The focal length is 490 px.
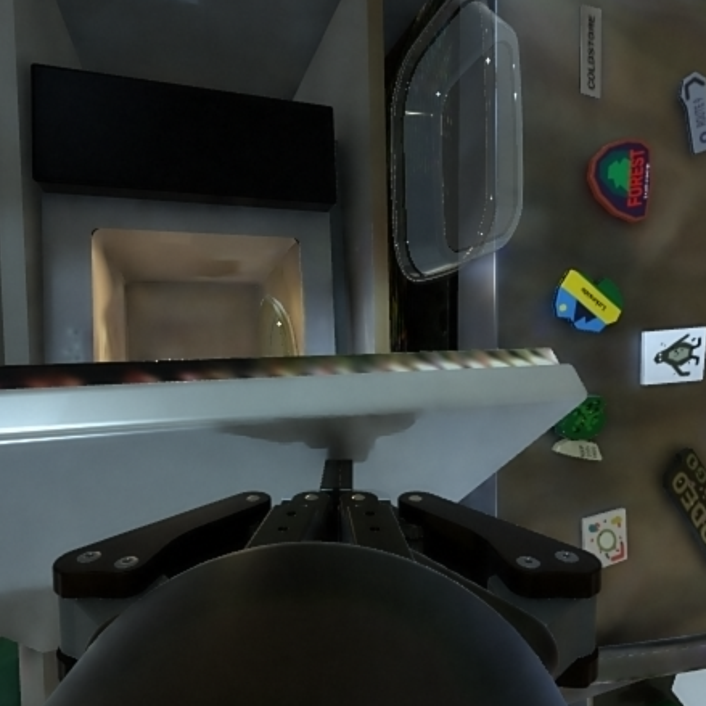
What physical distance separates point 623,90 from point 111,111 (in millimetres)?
482

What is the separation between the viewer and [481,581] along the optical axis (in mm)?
121

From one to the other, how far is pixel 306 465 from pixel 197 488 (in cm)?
4.3

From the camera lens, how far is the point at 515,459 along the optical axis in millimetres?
436

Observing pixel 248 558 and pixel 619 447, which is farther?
pixel 619 447

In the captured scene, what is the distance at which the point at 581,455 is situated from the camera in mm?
449

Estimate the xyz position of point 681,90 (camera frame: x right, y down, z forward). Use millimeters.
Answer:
(325, -259, 480)

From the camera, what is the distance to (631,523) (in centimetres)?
48.6

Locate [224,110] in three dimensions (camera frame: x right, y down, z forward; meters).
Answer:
(-0.129, -0.244, 0.487)

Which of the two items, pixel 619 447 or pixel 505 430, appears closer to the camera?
pixel 505 430

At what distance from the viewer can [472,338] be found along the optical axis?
1.503 ft

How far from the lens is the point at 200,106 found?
479mm

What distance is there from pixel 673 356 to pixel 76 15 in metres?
0.78

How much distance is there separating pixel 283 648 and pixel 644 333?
1.711ft

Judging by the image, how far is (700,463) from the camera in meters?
0.50

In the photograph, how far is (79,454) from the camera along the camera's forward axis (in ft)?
0.49

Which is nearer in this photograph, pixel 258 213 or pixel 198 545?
pixel 198 545
